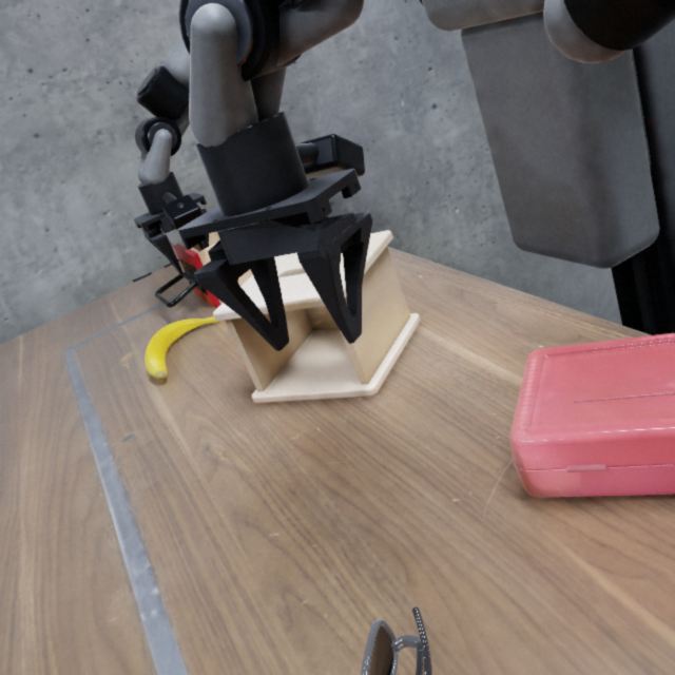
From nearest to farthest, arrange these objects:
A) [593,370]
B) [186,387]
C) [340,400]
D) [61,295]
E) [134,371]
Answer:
[593,370]
[340,400]
[186,387]
[134,371]
[61,295]

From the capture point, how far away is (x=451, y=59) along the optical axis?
153.5 centimetres

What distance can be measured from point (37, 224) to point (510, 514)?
109.9 centimetres

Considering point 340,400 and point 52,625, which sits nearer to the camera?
point 52,625

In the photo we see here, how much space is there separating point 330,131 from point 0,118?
0.617m

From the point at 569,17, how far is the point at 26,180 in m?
1.035

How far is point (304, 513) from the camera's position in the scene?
569 millimetres

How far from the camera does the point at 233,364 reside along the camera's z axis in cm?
87.5

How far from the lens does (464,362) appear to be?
0.689 metres

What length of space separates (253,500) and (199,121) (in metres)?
0.334

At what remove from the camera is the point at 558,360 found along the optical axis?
0.541m

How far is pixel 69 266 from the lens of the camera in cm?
134.1

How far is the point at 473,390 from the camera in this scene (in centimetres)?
64.1

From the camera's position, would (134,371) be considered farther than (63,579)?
Yes

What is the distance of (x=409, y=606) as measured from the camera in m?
0.449

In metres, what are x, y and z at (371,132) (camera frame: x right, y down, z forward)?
(0.072, -0.433, 1.507)

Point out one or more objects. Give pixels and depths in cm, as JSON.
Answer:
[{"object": "glasses", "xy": [383, 662], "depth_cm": 39.7}, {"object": "banana", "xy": [156, 352], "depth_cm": 93.4}]

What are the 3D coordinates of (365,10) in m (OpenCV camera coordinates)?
(0.056, -0.657, 1.433)
